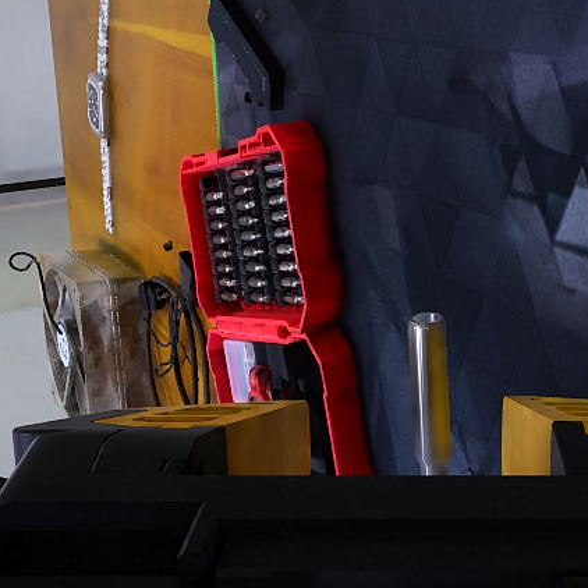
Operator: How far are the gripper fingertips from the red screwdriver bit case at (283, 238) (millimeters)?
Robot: 310 millimetres
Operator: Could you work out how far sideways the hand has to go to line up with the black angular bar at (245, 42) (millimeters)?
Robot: left: 87 millimetres
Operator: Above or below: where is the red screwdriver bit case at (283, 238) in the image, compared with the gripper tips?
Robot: above
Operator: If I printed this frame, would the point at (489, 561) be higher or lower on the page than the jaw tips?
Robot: lower
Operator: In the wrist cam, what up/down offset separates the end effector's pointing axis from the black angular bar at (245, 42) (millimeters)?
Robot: up: 41 millimetres
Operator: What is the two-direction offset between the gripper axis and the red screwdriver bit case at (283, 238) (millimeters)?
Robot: left: 68 millimetres, down: 47 millimetres
